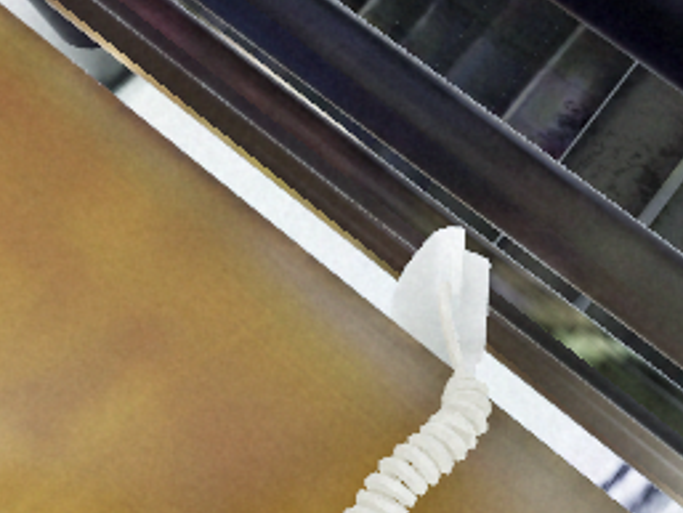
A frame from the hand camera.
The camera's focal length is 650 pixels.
Looking at this photo, what's the depth of pixel x=423, y=458? Use cm.

15.8

How far back from the lens is pixel x=461, y=259? Use cm.

21.8

distance from pixel x=447, y=275 to pixel x=423, y=259? Use cm.

1.4

How far into the scene is pixel x=447, y=280, counting from the camera? Use cm.

21.7

Range to pixel x=447, y=275? Use cm.

21.7

Is pixel x=423, y=259 or is pixel x=445, y=317 the farther one from the camera?

pixel x=423, y=259

